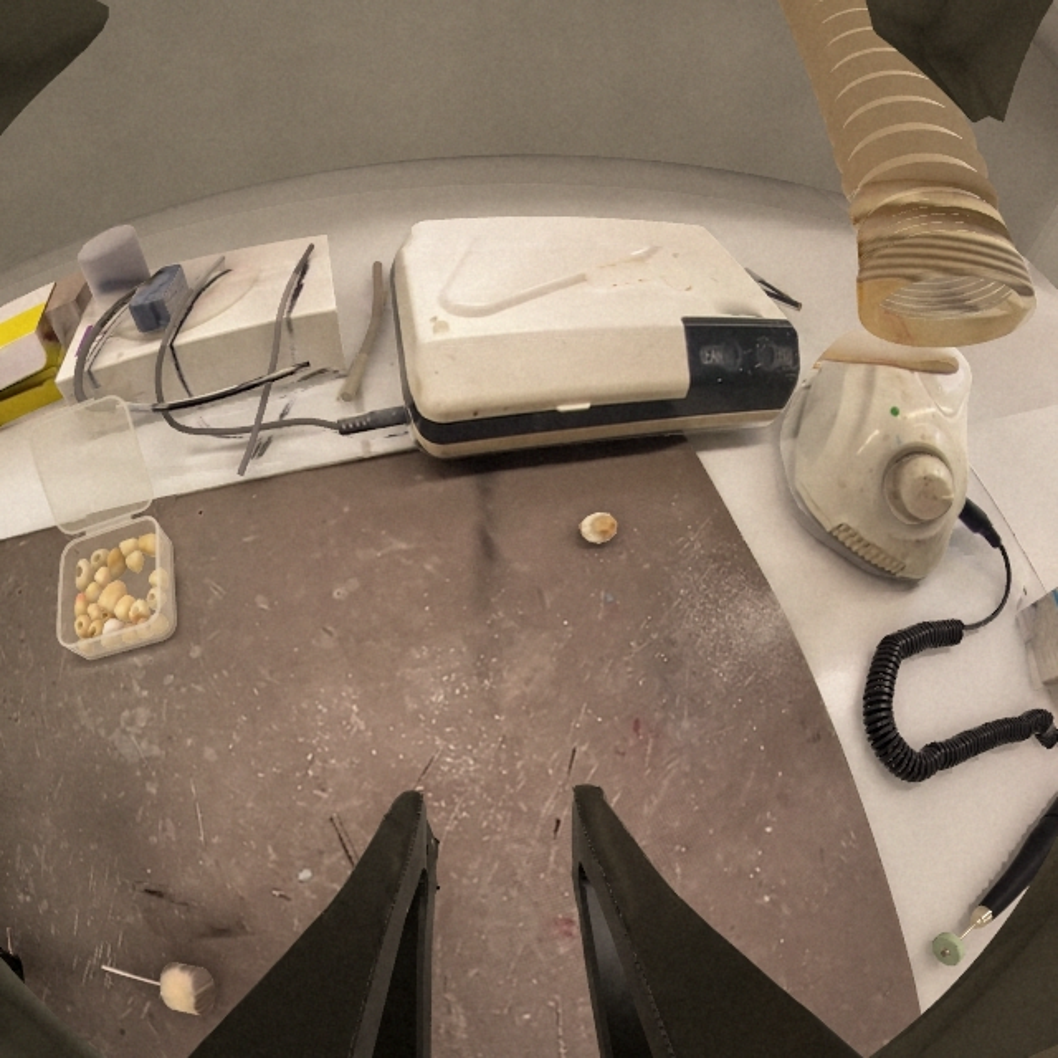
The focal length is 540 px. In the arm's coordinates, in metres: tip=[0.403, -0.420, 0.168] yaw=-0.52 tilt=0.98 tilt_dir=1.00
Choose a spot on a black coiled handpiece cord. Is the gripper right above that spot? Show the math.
Black coiled handpiece cord: pixel (895, 761)
Spot straight below the gripper: (483, 818)
Gap right in the picture ≈ 0.183 m
Gap up in the picture ≈ -0.004 m
Picture right, in the arm's axes = (cos(yaw), sin(yaw)) = (cos(-0.52), sin(-0.52)) = (0.868, -0.497)
Picture up, in the arm's axes = (-sin(yaw), cos(yaw)) = (0.497, 0.868)
Move = gap right * picture right + gap up * picture up = 0.183 * (0.868, -0.497) + (-0.004) * (0.497, 0.868) = (0.157, -0.094) m
Target = tip + move = (0.403, -0.420) + (0.157, -0.094) = (0.560, -0.514) m
Distance to move = sqrt(0.157^2 + (-0.094)^2) = 0.183 m
Lined up (within 0.02 m)? 0.183 >= 0.02, so no
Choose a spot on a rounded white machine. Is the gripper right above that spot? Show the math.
Rounded white machine: pixel (872, 483)
Spot straight below the gripper: (483, 818)
Gap right in the picture ≈ 0.190 m
Gap up in the picture ≈ 0.126 m
Picture right, in the arm's axes = (cos(yaw), sin(yaw)) = (cos(-0.52), sin(-0.52)) = (0.868, -0.497)
Picture up, in the arm's axes = (-sin(yaw), cos(yaw)) = (0.497, 0.868)
Move = gap right * picture right + gap up * picture up = 0.190 * (0.868, -0.497) + 0.126 * (0.497, 0.868) = (0.228, 0.015) m
Target = tip + move = (0.403, -0.420) + (0.228, 0.015) = (0.631, -0.405) m
Distance to move = sqrt(0.228^2 + 0.015^2) = 0.228 m
Lined up (within 0.02 m)? 0.228 >= 0.02, so no
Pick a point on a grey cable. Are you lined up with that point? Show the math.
Grey cable: pixel (114, 306)
Spot straight below the gripper: (483, 818)
Gap right in the picture ≈ -0.207 m
Gap up in the picture ≈ 0.228 m
Picture right, in the arm's axes = (cos(yaw), sin(yaw)) = (cos(-0.52), sin(-0.52)) = (0.868, -0.497)
Picture up, in the arm's axes = (-sin(yaw), cos(yaw)) = (0.497, 0.868)
Move = gap right * picture right + gap up * picture up = -0.207 * (0.868, -0.497) + 0.228 * (0.497, 0.868) = (-0.066, 0.301) m
Target = tip + move = (0.403, -0.420) + (-0.066, 0.301) = (0.337, -0.119) m
Distance to move = sqrt((-0.066)^2 + 0.301^2) = 0.308 m
Lined up (within 0.02 m)? 0.308 >= 0.02, so no
